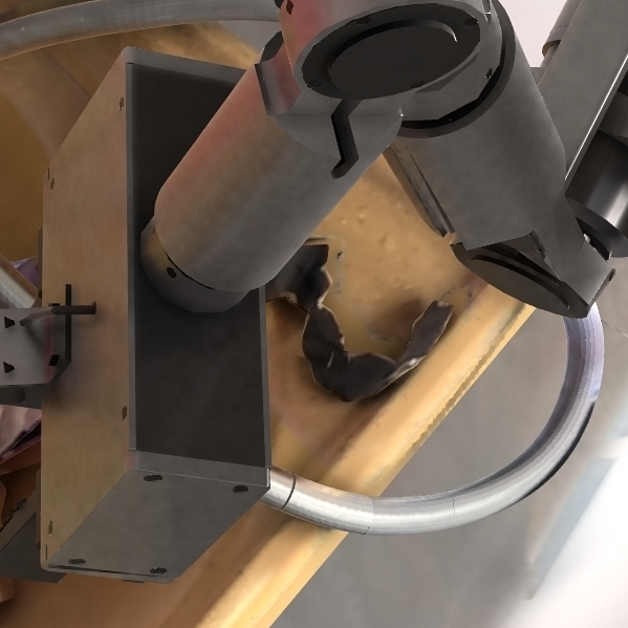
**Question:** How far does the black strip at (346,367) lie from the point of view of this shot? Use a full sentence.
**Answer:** Judging by eye, the black strip at (346,367) is 100.4 cm from the camera.

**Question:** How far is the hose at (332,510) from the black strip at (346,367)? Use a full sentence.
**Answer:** The distance of the hose at (332,510) from the black strip at (346,367) is about 7.1 cm.

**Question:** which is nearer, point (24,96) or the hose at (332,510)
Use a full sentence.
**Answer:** From the camera's viewpoint, the closer of point (24,96) and the hose at (332,510) is the hose at (332,510).

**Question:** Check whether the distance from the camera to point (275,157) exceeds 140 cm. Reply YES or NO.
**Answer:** NO

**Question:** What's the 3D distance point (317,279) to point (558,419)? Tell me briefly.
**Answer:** The 3D distance between point (317,279) and point (558,419) comes to 11.8 cm.

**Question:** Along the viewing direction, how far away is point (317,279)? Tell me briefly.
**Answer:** Point (317,279) sits 103.4 cm from the camera.

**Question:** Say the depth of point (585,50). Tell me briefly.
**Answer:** From the lens, point (585,50) is about 86.0 cm away.

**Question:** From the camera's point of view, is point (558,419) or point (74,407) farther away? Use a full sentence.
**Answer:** Between point (74,407) and point (558,419), the object deeper in the scene is point (558,419).

